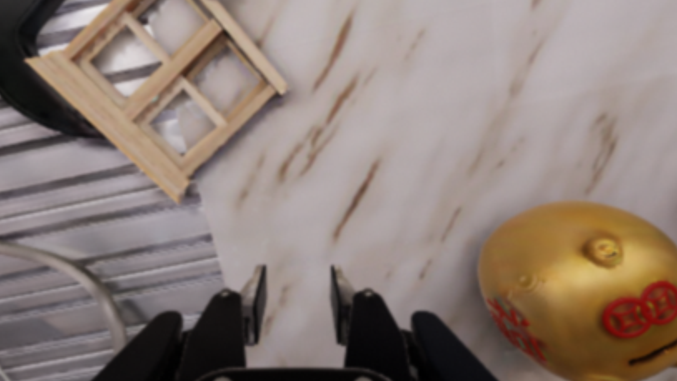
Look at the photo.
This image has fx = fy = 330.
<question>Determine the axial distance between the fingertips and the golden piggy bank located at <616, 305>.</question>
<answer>Around 3.1 cm.</answer>
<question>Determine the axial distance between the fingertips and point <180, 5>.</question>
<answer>Around 15.0 cm.</answer>
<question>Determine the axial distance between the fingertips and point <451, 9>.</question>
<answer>Around 15.1 cm.</answer>
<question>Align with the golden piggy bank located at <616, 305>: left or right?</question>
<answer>Right.</answer>
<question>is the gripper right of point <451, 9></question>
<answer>No.</answer>
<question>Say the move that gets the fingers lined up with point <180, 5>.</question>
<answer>Left 10.1 cm and up 17.6 cm.</answer>
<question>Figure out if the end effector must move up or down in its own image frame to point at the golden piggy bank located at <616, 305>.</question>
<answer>Down.</answer>
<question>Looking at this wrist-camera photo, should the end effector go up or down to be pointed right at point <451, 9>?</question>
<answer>Up.</answer>
